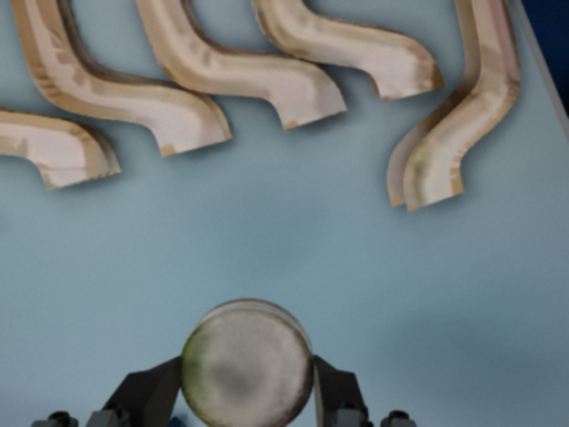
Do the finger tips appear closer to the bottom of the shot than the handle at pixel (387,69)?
yes
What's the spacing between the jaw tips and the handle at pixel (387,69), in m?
0.167 m
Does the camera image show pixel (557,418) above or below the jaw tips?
below
